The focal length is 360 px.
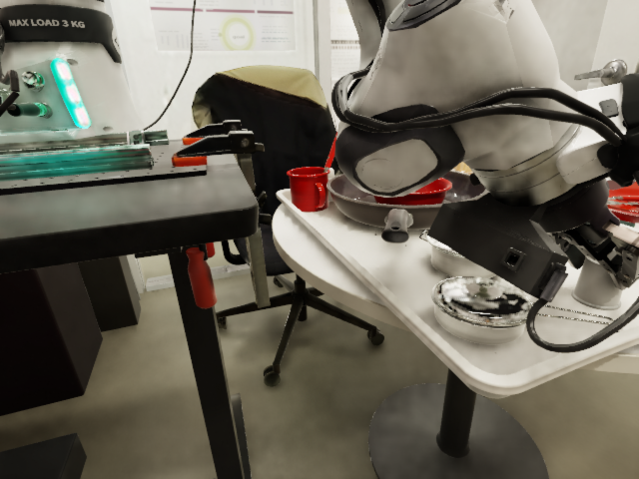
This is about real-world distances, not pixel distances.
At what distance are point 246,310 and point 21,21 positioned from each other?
4.184 ft

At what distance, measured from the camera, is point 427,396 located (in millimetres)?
1184

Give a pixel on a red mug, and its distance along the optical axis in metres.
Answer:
(312,188), 0.722 metres

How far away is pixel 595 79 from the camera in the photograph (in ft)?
4.57

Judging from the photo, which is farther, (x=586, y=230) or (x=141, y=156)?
(x=141, y=156)

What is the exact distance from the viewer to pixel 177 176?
396 mm

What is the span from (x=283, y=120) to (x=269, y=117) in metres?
0.06

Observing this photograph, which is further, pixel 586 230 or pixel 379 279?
pixel 379 279

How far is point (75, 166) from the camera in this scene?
1.332 ft

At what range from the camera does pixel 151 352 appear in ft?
4.79

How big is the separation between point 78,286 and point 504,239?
5.055 feet

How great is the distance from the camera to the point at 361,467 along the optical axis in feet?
3.24

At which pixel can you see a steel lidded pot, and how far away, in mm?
(441,314), 365 mm

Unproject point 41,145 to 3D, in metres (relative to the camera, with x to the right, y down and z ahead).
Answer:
(-0.452, -0.153, 0.577)

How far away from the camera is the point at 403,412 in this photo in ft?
3.70

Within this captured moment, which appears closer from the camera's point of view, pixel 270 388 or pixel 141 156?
pixel 141 156

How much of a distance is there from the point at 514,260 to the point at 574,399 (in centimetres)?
124.6

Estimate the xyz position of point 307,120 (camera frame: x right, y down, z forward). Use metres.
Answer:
(-0.055, -0.521, 1.553)

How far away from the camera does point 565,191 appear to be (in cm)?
27.7

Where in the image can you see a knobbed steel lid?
(510, 311)
